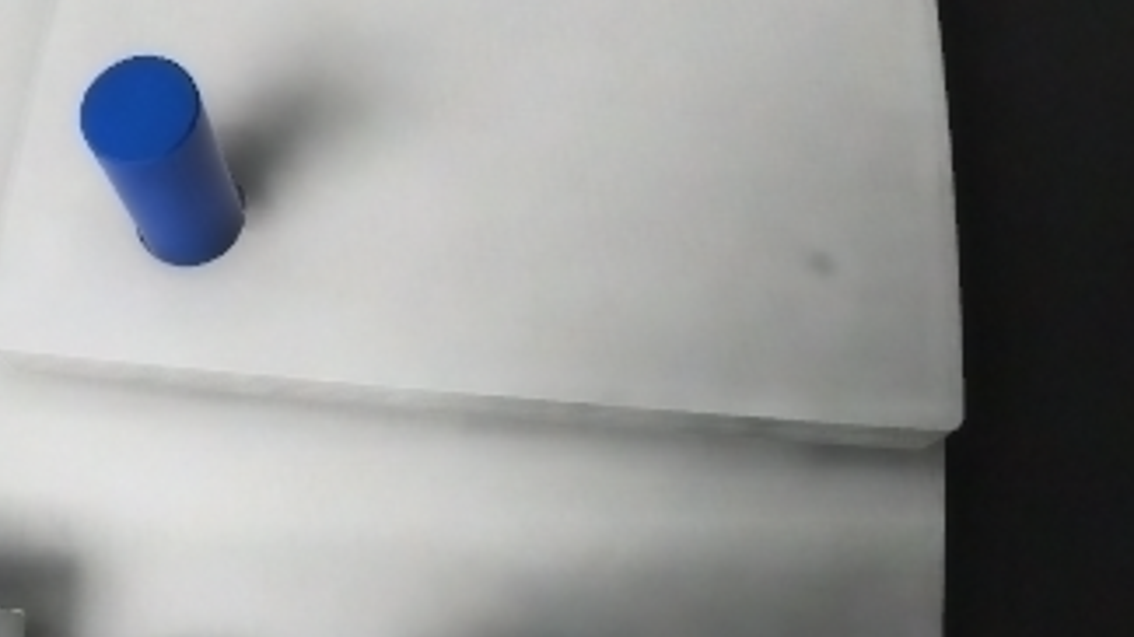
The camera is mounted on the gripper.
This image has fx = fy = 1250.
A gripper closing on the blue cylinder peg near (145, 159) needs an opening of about 0.015 meters.
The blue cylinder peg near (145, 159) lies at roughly 0.152 meters from the camera.
